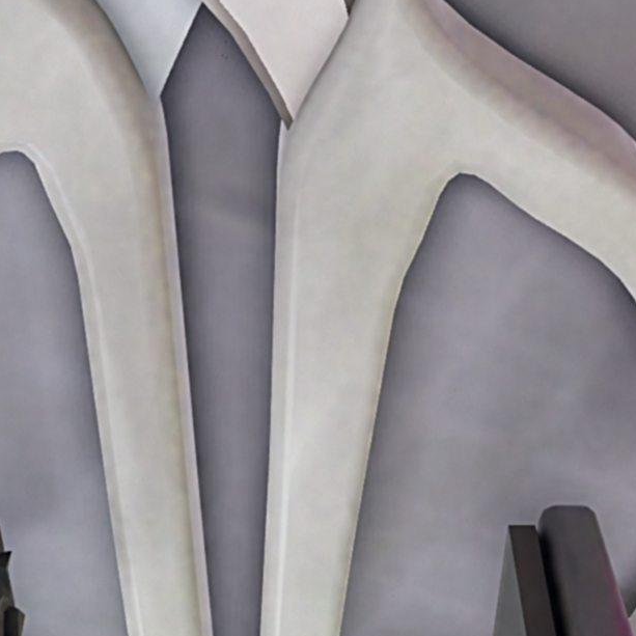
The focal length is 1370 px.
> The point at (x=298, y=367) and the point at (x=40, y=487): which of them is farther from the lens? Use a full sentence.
Out of the point at (x=298, y=367) and the point at (x=40, y=487), the one further from the camera is the point at (x=40, y=487).
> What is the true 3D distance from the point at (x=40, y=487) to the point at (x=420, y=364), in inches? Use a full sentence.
The 3D distance between the point at (x=40, y=487) and the point at (x=420, y=364) comes to 1.4in.
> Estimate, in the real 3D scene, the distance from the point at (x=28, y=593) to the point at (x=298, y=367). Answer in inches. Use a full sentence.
The distance of the point at (x=28, y=593) from the point at (x=298, y=367) is about 1.9in.
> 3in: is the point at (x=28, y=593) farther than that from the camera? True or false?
true
